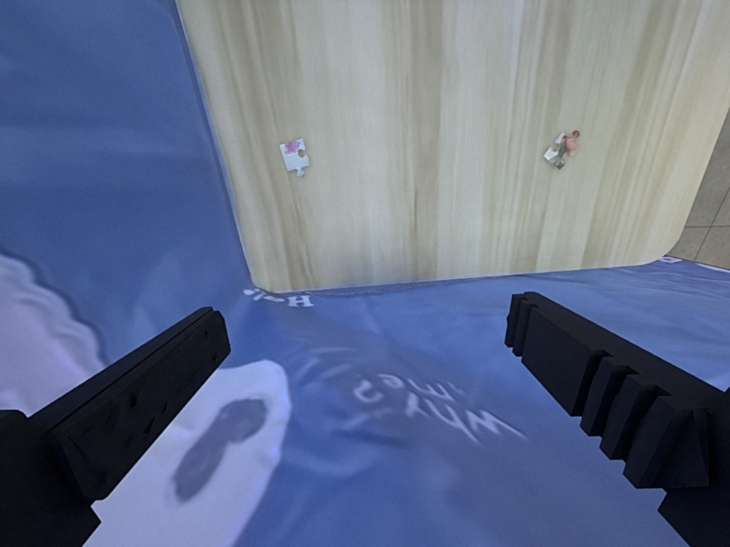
Can you tell if the spot at [18, 58] is more than 5 cm away from the camera? (yes/no)
yes
At what distance from the camera does the spot at [155, 18] appear?
about 20.0 cm
Please estimate how far the spot at [364, 367] lies from the spot at [64, 15].
about 30.0 cm
